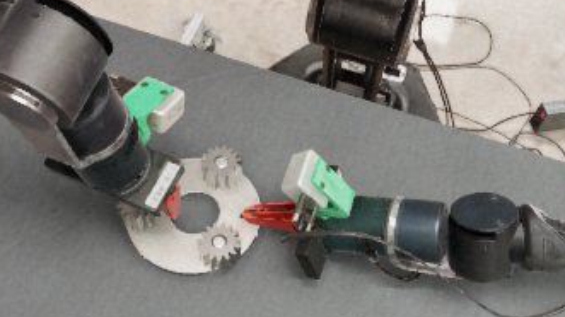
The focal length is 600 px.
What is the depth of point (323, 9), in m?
0.997
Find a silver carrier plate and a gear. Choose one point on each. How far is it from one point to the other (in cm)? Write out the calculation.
Silver carrier plate: pixel (159, 251), depth ≈ 60.0 cm
Gear: pixel (226, 178), depth ≈ 63.3 cm
Offset in the image plane ≈ 9.5 cm
Depth offset = 63.3 − 60.0 = 3.3 cm
Straight-line distance = √(offset in the image plane² + depth offset²) = √(9.5² + 3.3²) = 10.1 cm
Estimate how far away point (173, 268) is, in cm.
59.2
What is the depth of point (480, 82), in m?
2.024
